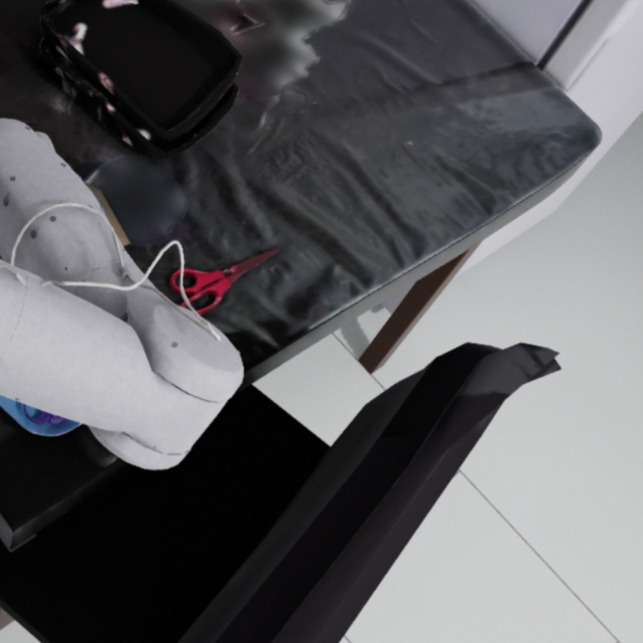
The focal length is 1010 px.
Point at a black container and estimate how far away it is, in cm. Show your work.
Position in the image: (131, 74)
Edge pixels: (91, 113), (180, 5)
Apparent size = √((180 - 91)² + (113 - 5)²) = 140 px
Actual size ≈ 19.0 cm
Depth = focal length · actual size / apparent size = 1010 · 19.0 / 140 = 137.1 cm
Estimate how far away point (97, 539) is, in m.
1.442
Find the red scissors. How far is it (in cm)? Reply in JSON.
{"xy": [209, 280], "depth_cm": 130.2}
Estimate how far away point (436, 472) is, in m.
1.038
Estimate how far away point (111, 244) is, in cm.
89.3
